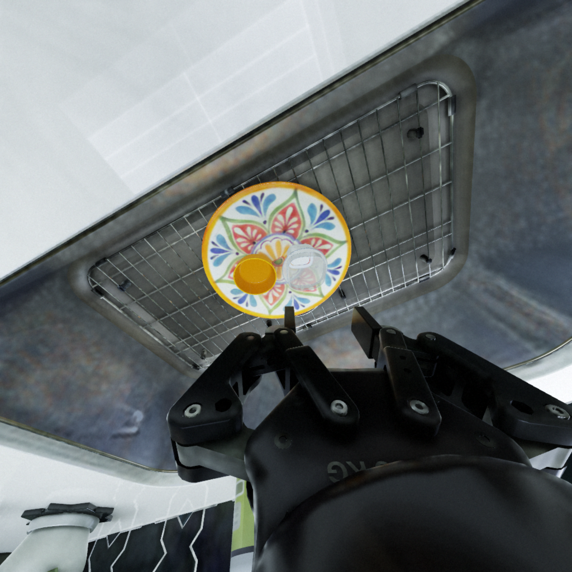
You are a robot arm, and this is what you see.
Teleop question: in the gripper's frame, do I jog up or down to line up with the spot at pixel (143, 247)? Up.
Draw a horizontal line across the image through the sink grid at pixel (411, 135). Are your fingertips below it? Yes.
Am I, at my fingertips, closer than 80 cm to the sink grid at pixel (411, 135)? Yes.
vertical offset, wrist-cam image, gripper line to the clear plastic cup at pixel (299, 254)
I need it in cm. Up: 2 cm.
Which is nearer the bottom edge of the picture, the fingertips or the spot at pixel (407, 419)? The spot at pixel (407, 419).
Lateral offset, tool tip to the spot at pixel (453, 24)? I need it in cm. Right: 7 cm.
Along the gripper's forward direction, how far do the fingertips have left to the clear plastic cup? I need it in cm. 17 cm.
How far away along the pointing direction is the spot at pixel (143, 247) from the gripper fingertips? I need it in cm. 23 cm.
